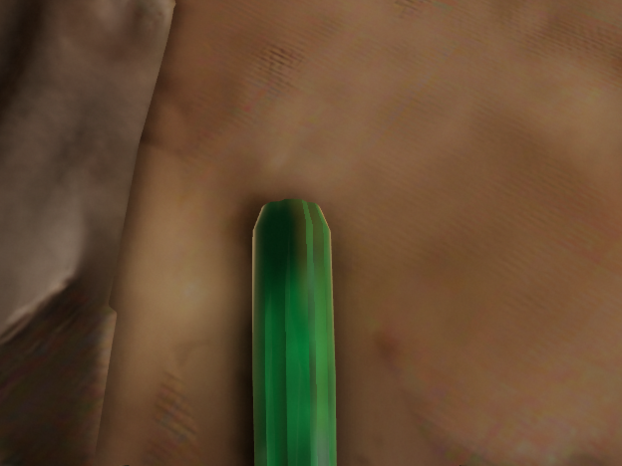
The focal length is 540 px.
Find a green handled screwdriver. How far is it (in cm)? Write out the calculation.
Position in the image: (288, 419)
Edge pixels: (252, 372), (335, 371)
Span in the image = sqrt((335 - 252)**2 + (372 - 371)**2) = 83 px
Actual span ~ 1.7 cm
Distance = focal length * actual span / span in the image = 540 * 1.7 / 83 = 11.1 cm
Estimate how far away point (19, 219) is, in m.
0.12
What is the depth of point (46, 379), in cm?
11.6
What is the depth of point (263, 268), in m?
0.12
